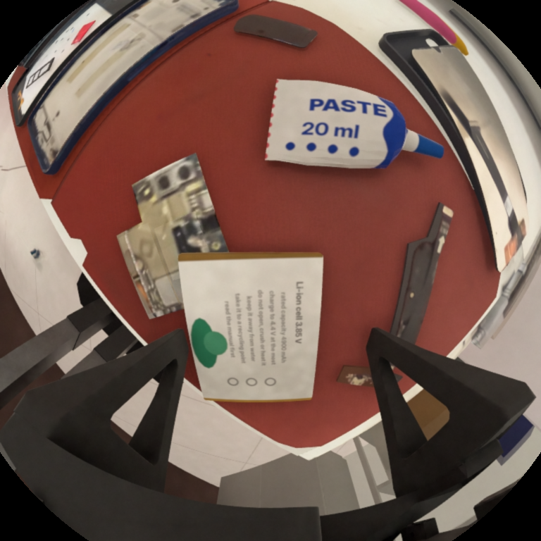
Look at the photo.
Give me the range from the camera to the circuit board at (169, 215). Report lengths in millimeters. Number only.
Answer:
94
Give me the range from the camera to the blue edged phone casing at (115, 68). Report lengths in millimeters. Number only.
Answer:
70
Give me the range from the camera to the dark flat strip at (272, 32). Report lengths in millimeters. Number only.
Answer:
72
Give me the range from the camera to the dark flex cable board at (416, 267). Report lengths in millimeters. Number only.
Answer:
99
